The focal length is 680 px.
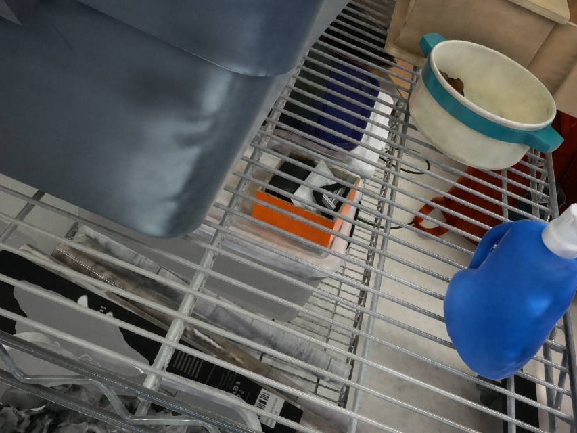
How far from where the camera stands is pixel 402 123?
62.5 centimetres

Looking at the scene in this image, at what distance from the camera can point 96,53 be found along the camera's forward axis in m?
0.34

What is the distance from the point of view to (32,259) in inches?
15.42

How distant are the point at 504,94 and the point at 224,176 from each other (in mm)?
378

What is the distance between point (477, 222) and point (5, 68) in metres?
0.37

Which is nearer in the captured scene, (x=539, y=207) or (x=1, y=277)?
(x=1, y=277)

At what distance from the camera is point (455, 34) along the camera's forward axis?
684 millimetres

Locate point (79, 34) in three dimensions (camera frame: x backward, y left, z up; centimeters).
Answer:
(-33.0, 10.1, 8.8)

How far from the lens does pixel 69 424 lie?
0.80 meters

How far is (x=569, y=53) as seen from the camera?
683 millimetres

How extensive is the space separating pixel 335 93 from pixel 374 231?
17.1 cm

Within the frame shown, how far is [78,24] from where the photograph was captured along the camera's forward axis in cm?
32.6

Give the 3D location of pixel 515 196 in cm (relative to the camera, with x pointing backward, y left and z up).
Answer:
(-60.1, -20.3, 1.8)

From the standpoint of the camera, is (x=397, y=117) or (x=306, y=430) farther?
(x=397, y=117)

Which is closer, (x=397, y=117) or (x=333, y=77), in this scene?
(x=333, y=77)

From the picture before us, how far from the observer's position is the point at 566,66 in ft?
2.27

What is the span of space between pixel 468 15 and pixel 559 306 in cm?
37.9

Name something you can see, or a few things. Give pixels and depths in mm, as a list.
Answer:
- white pot (492, 124): 563 mm
- blue detergent bottle (493, 310): 409 mm
